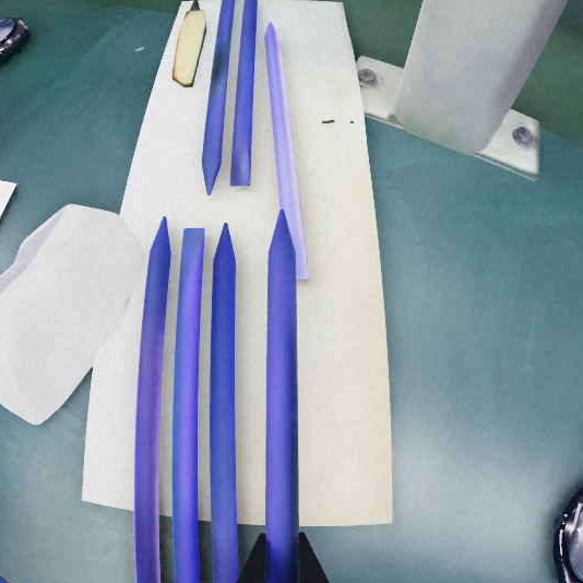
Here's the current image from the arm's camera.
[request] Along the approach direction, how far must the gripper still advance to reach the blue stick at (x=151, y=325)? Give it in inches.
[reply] About 2 in.
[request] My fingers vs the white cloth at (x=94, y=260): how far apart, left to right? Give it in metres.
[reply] Left: 0.07 m.
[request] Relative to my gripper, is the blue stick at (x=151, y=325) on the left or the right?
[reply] Left.
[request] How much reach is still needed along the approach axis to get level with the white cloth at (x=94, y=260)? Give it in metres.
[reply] About 0.06 m.
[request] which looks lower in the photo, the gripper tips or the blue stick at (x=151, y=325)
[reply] The gripper tips.
